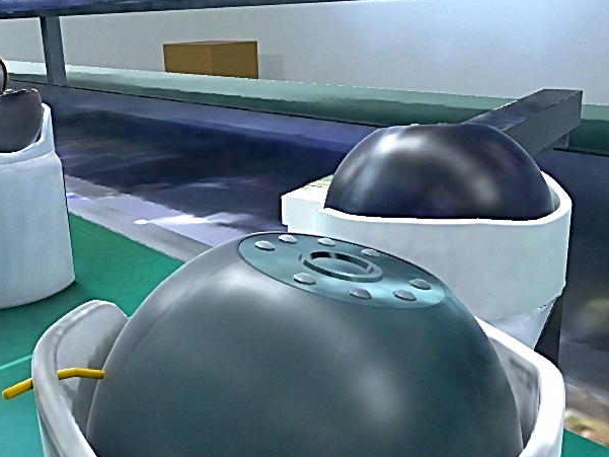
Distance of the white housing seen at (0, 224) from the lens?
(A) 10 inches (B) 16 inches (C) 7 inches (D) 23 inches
(B)
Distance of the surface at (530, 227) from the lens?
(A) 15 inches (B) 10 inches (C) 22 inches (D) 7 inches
(D)
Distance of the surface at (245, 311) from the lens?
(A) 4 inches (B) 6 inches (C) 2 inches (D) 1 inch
(A)
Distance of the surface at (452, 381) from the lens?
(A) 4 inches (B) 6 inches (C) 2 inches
(A)
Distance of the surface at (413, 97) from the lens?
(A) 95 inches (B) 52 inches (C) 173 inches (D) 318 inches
(B)
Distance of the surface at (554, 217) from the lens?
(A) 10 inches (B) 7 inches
(B)
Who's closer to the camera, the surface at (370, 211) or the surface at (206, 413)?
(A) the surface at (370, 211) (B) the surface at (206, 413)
(B)
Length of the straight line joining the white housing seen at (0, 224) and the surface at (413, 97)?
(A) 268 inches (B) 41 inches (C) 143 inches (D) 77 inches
(B)
